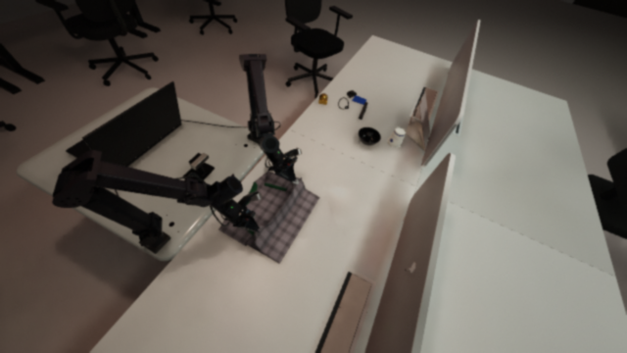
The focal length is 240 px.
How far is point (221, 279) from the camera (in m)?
0.81
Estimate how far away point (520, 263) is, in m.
0.97
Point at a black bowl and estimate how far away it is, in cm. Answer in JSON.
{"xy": [361, 134], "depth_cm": 130.1}
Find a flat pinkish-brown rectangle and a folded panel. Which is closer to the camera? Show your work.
Flat pinkish-brown rectangle: at (337, 339), depth: about 74.6 cm
Folded panel: at (412, 131), depth: about 137.1 cm
Compare the depths: 74.6 < 137.1
Closer: flat pinkish-brown rectangle
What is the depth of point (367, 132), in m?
1.27
